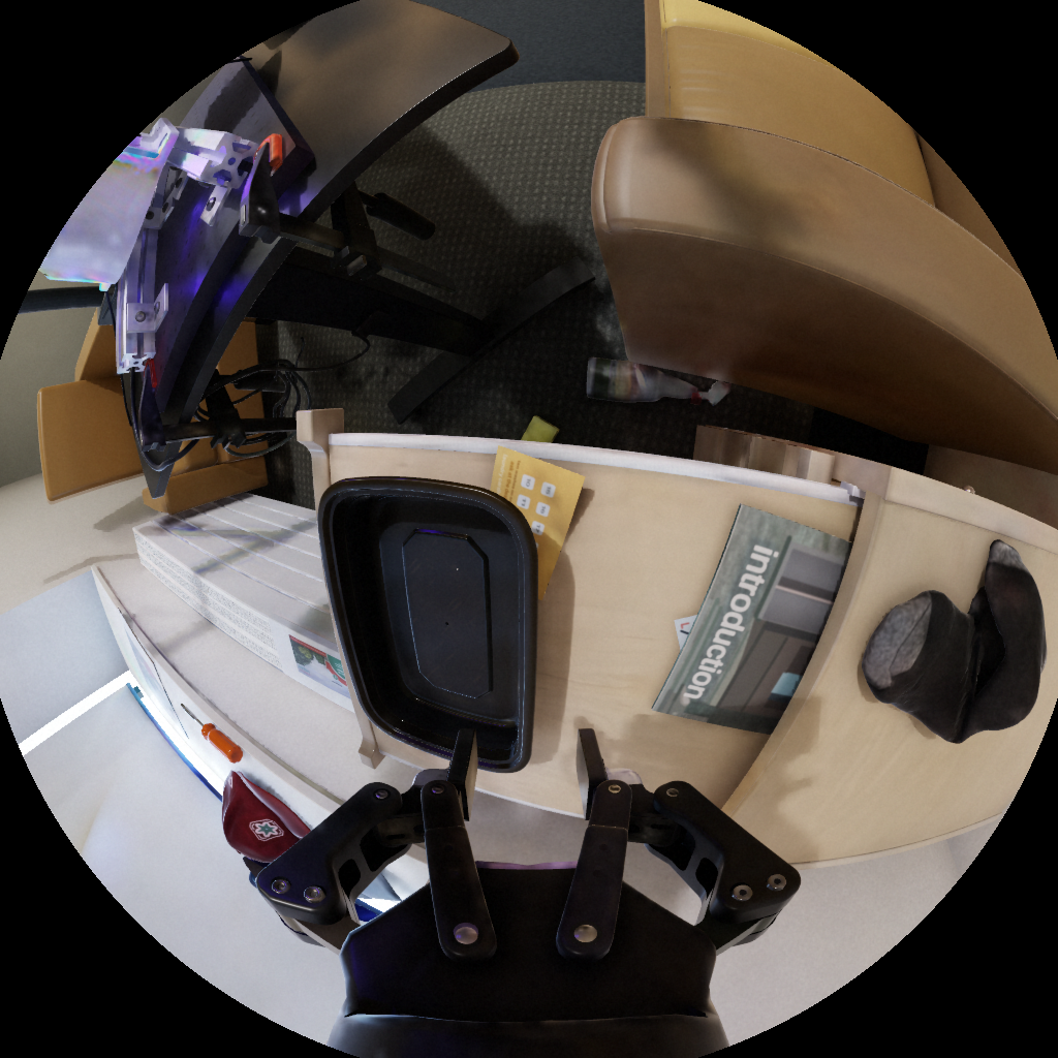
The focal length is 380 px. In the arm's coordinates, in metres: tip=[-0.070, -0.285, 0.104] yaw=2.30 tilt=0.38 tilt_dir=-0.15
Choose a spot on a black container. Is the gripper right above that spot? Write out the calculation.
Black container: pixel (438, 553)
Spot straight below the gripper: (574, 625)
Gap right in the image ≈ -0.092 m
Gap up in the image ≈ 0.043 m
Image right, in the arm's axes = (cos(yaw), sin(yaw)) = (cos(2.30), sin(2.30)) = (-0.666, 0.746)
Image up, in the arm's axes = (-sin(yaw), cos(yaw)) = (-0.746, -0.666)
Move = gap right × image right + gap up × image up = -0.092 × (-0.666, 0.746) + 0.043 × (-0.746, -0.666) = (0.029, -0.097) m
Goal = tip + move = (-0.070, -0.285) + (0.029, -0.097) = (-0.041, -0.382) m
Length of the move = √(0.029² + (-0.097)²) = 0.101 m
Lined up (within 0.02 m)? 0.101 ≥ 0.02, so no
